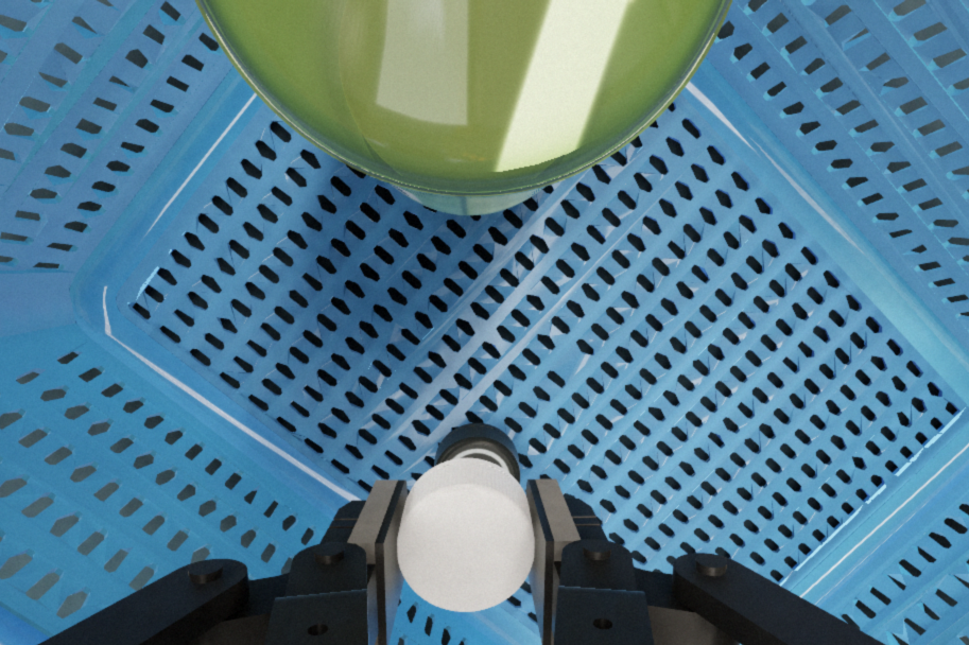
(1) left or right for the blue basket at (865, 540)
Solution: Right.
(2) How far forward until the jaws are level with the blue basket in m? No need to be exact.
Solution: Around 0.09 m.
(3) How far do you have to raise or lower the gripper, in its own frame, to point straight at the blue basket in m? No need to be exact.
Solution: 0.05 m down.
